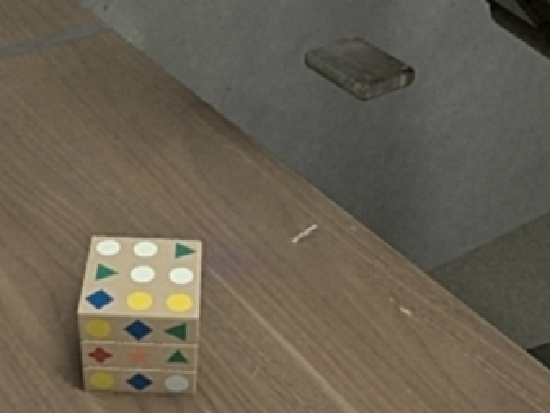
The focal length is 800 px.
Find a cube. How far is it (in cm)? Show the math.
Pixel: (134, 356)
Edges: (135, 393), (141, 238)
Span in the image = √((141 − 135)² + (393 − 238)²) = 155 px
Physical span ≈ 7.8 cm
Depth = focal length × physical span / span in the image = 800 × 7.8 / 155 = 40.3 cm
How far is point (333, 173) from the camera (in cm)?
139.8
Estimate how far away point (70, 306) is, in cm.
45.2
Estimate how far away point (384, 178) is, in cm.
149.7
